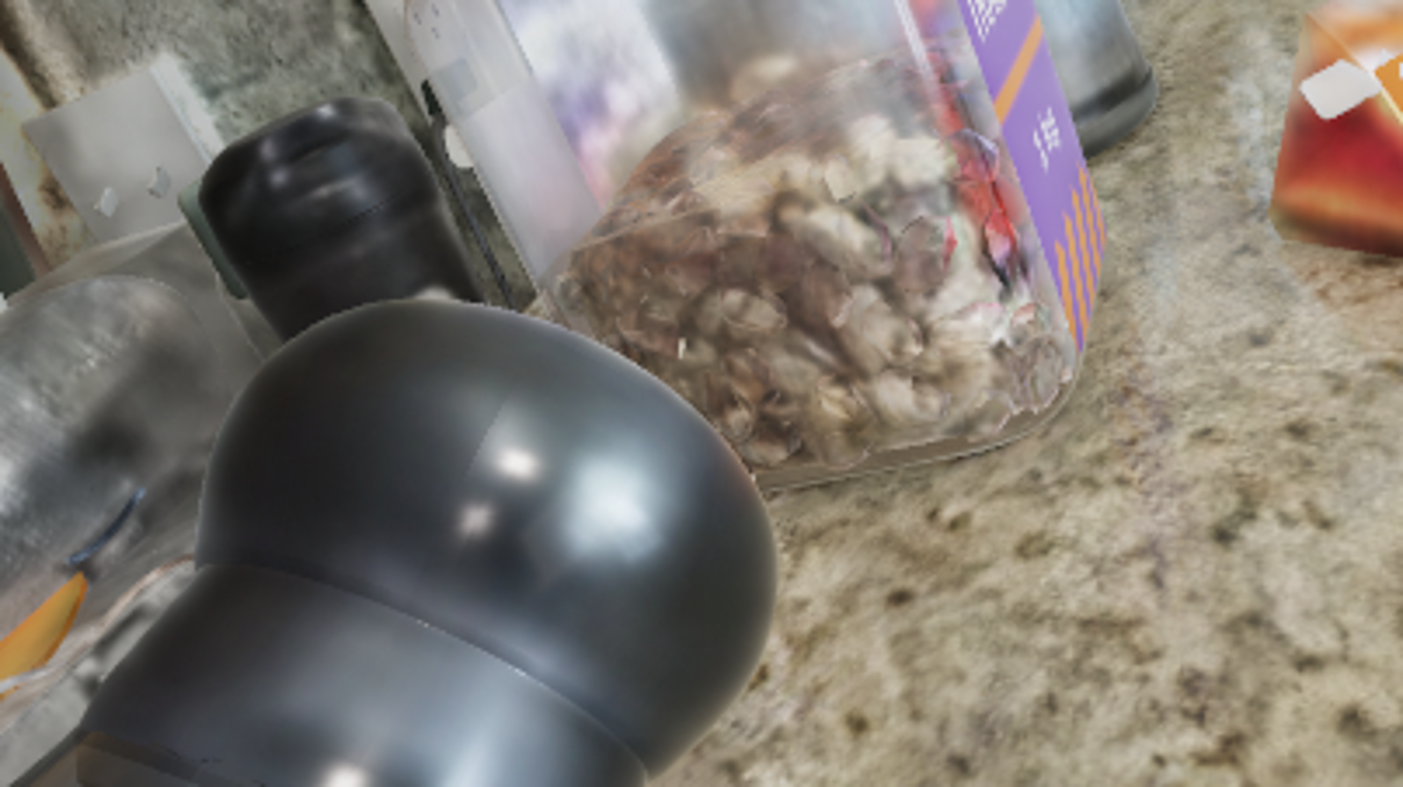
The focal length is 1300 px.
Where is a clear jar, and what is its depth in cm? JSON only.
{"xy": [701, 95], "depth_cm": 26.0}
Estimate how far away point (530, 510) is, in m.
0.097
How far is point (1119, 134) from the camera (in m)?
0.439
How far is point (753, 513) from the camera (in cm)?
11.2
